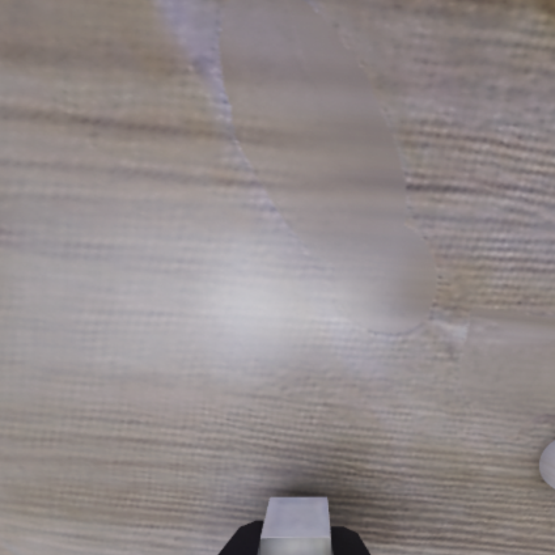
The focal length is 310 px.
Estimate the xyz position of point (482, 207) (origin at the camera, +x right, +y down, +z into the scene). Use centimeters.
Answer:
(10.0, -3.0, 14.8)

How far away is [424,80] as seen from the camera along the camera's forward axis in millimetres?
158

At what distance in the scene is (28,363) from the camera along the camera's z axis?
16.5 centimetres

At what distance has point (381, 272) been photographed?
150 mm

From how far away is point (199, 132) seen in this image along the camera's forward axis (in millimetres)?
167

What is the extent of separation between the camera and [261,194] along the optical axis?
161 mm

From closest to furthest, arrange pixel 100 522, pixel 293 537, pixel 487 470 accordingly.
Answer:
pixel 293 537 → pixel 487 470 → pixel 100 522

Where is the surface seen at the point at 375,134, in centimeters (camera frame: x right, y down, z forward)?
(4.8, -6.1, 15.8)

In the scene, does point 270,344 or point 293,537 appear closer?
point 293,537

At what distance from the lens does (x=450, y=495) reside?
132mm

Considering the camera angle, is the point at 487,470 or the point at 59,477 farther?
the point at 59,477

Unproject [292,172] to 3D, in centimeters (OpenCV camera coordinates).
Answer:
(1.0, -4.4, 16.0)

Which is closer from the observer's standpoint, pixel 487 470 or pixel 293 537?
pixel 293 537

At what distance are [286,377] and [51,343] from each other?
117 mm

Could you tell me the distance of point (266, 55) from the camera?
0.167 m

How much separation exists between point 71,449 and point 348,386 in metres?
0.147

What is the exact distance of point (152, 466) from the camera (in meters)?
0.152

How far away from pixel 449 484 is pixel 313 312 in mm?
117

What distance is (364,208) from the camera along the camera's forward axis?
154mm

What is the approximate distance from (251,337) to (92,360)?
81mm

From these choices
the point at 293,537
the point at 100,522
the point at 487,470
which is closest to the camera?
the point at 293,537

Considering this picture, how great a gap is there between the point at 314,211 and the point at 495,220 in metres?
0.087

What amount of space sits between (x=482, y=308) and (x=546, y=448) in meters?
0.083
